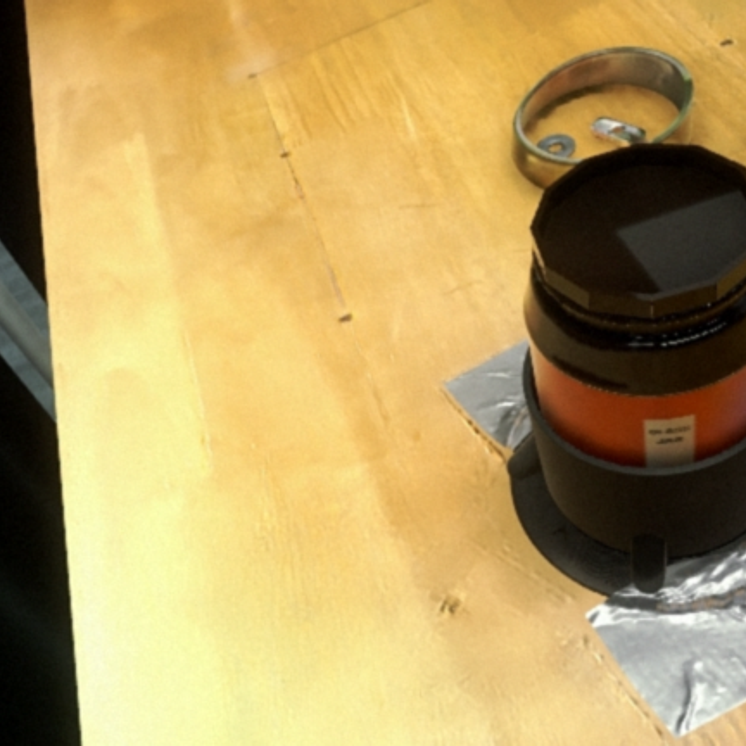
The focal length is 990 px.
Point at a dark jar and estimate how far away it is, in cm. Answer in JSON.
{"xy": [627, 233], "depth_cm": 27.6}
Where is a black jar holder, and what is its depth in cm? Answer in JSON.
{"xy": [679, 508], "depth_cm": 31.0}
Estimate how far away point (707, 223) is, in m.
0.27
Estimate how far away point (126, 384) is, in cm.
48.4
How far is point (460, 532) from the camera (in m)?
0.38
